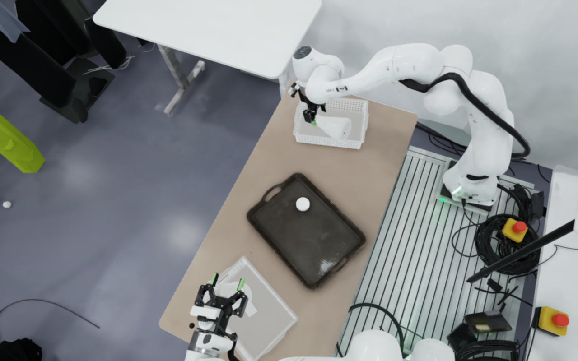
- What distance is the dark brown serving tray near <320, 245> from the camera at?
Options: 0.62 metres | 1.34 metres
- 1.34 metres
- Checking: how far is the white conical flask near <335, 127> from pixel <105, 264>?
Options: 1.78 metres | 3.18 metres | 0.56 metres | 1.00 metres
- 1.78 metres
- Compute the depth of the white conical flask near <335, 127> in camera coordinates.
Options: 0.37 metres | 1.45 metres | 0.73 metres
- 1.45 metres
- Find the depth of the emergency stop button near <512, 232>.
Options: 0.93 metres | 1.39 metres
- 1.39 metres
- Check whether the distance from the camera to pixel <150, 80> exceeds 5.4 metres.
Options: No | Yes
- No
